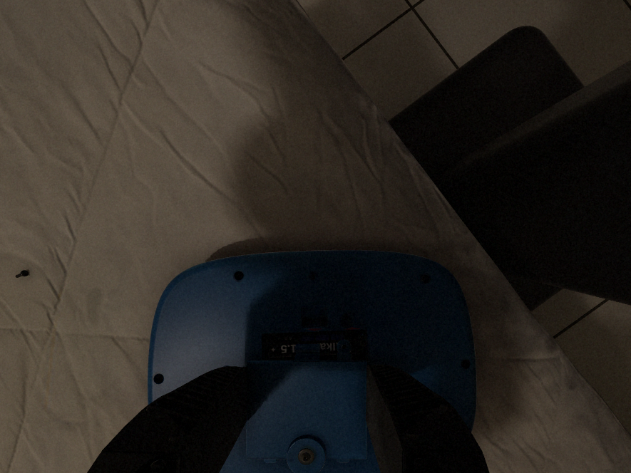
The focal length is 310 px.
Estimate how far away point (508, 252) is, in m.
0.383
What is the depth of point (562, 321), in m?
0.830
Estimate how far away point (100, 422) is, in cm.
19.3
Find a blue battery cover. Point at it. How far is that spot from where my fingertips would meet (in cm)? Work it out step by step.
Where the fingertips would meet: at (307, 382), depth ≈ 15.1 cm
Blue battery cover: at (280, 417), depth ≈ 14.2 cm
Ahead = object depth − fingertip depth = 14.2 − 15.1 = -0.9 cm
Right of the fingertips ≈ -1.2 cm
Down from the fingertips ≈ 1.2 cm
Distance = √(ahead² + right² + down²) = √((-0.9)² + (-1.2)² + 1.2²) = 1.9 cm
